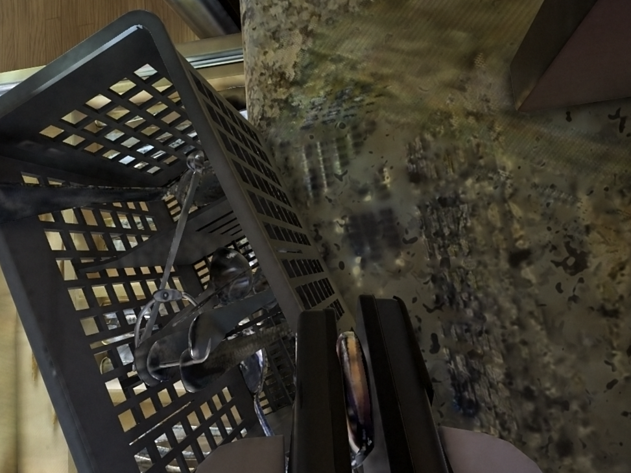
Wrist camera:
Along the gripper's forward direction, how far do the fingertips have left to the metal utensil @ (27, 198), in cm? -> around 9.8 cm
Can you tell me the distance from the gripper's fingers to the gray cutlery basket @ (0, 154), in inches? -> around 7.1 in
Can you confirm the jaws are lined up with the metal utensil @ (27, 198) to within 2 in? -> no
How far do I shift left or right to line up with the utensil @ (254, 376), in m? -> left: 0.036 m
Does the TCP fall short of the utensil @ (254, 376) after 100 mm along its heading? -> yes
